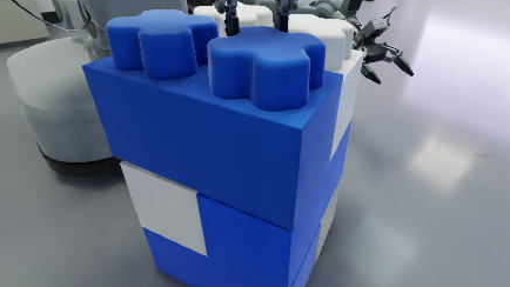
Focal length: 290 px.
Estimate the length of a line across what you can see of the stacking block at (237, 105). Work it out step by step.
Physical size ≈ 30.8 cm
Endpoints: (110, 53), (332, 145)
Size in pixels = sqrt((332 - 110)^2 + (145 - 53)^2) = 240 px
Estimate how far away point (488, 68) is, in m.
1.75
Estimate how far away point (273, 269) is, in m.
0.43
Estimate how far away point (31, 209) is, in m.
0.73
